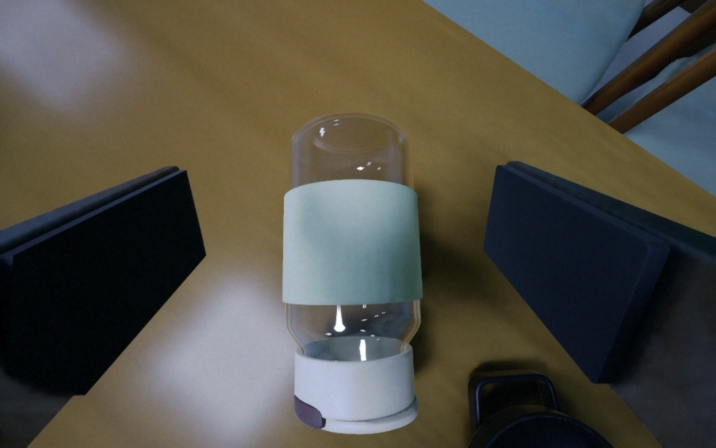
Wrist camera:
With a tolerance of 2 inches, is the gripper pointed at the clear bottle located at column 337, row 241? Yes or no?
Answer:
yes
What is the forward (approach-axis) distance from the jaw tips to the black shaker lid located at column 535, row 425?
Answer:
approximately 1.2 inches
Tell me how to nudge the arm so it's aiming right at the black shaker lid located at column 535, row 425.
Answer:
right by 4.4 inches and down by 5.9 inches
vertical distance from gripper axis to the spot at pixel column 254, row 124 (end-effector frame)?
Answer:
up by 0.4 inches
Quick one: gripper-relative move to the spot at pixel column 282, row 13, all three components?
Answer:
left by 2.1 inches, up by 3.6 inches and forward by 8.6 inches
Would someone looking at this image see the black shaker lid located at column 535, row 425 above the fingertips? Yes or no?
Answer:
no
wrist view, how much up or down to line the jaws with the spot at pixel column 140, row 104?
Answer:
up by 0.9 inches
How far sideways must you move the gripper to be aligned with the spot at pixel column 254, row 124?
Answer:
left by 2.9 inches
